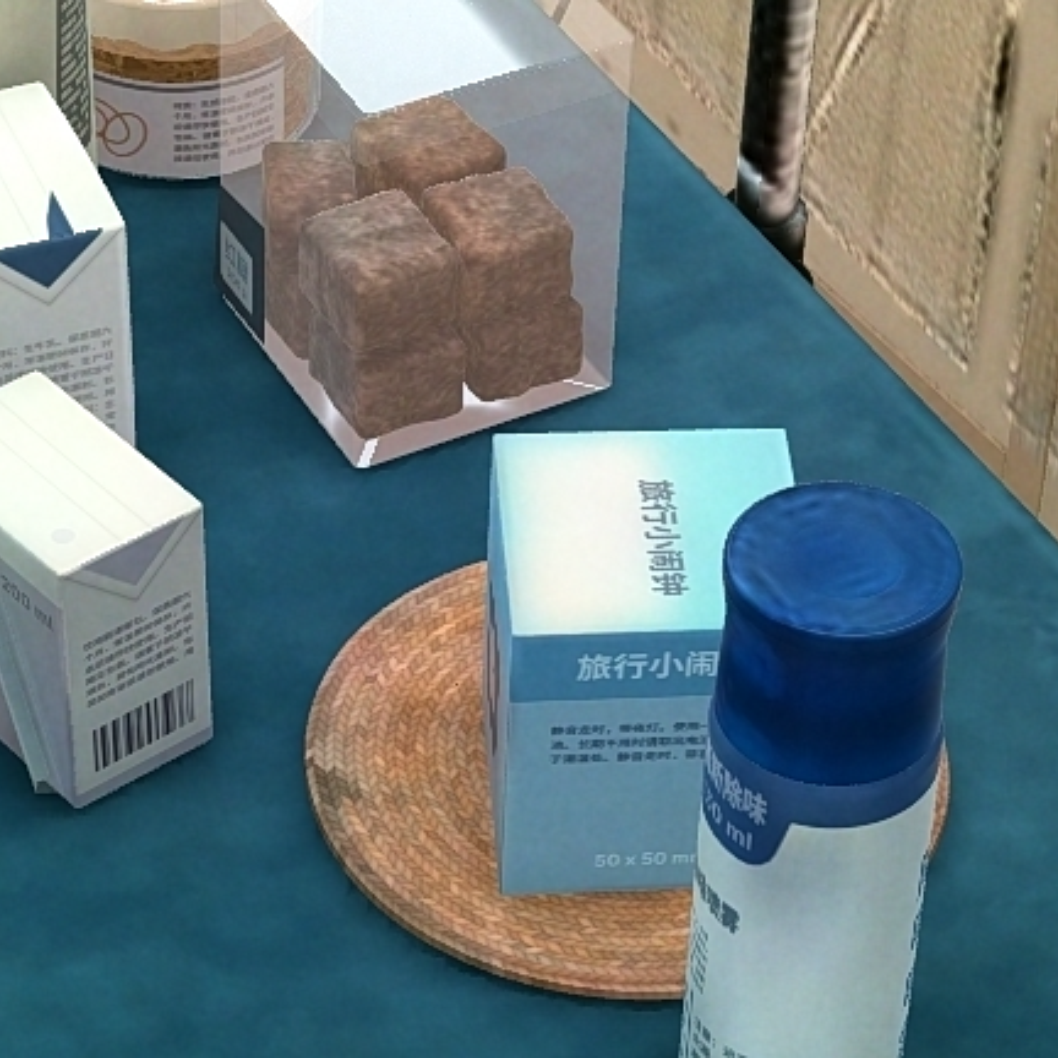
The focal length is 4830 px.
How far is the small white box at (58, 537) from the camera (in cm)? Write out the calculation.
Real span ≈ 10.3 cm
Endpoints: (37, 372), (93, 800)
Span in pixels = √((93 - 37)² + (800 - 372)²) = 432 px
Depth = focal length · real span / span in pixels = 4830 · 10.3 / 432 = 115.2 cm
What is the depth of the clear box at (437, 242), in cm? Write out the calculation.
Real span ≈ 11.1 cm
Endpoints: (215, 229), (619, 254)
Span in pixels = √((619 - 215)² + (254 - 229)²) = 405 px
Depth = focal length · real span / span in pixels = 4830 · 11.1 / 405 = 132.4 cm
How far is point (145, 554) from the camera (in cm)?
110.9
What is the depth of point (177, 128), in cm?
132.6
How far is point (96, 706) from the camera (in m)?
1.131
